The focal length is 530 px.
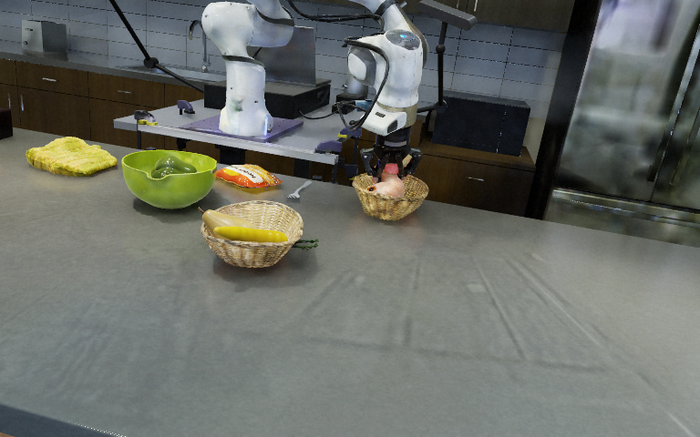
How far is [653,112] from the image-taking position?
2416mm

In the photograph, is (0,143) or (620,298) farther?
(0,143)

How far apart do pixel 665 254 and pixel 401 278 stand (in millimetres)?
676

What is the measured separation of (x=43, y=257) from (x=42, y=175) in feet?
1.471

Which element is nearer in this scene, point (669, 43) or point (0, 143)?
point (0, 143)

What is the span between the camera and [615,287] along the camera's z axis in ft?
3.237

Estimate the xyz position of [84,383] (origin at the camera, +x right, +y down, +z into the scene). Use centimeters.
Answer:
(-28.6, 17.8, 57.4)

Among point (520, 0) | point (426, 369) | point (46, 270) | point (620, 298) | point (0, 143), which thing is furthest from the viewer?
point (520, 0)

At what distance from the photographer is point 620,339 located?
0.805m

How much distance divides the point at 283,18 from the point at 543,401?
121.5cm

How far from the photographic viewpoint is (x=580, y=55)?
2583mm

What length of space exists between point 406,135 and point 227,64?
663 mm

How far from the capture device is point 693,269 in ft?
3.689

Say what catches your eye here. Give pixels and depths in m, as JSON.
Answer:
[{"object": "lime green bowl", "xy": [136, 179], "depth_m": 1.020}, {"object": "wicker basket", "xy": [377, 203], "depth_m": 1.149}, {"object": "food packet", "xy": [260, 177], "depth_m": 1.284}, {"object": "yellow-green cloth", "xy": [77, 159], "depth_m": 1.235}]

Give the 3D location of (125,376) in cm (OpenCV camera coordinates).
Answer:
(-25.0, 17.6, 59.3)

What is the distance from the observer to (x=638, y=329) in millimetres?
842

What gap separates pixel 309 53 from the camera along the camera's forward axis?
209.8cm

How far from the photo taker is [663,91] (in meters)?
2.382
